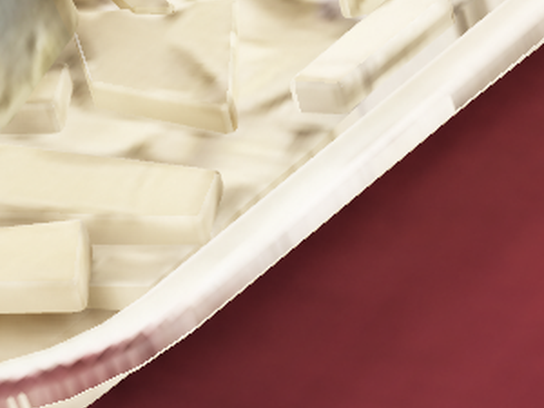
Question: Would you say point (234,104) sits under 500 mm away from the camera?
Answer: yes

Question: Camera distance of point (292,332) (millimeters)? Reply in plain English.
Answer: About 313 mm.

Question: Camera distance of point (488,214) (millimeters)? Reply in plain English.
Answer: It's about 321 mm away.

Question: Does point (443,13) sit beyond the 250 mm mark from the camera?
Answer: yes

Question: Quick one: depth of point (22,140) (millimeters)? Reply in plain English.
Answer: Approximately 332 mm.

Question: Distance of point (66,22) from camera < 100 mm?
Answer: no

Question: What's the distance to point (185,151) from the camera position (millimeters)? Reply in plain English.
Answer: Close to 323 mm.

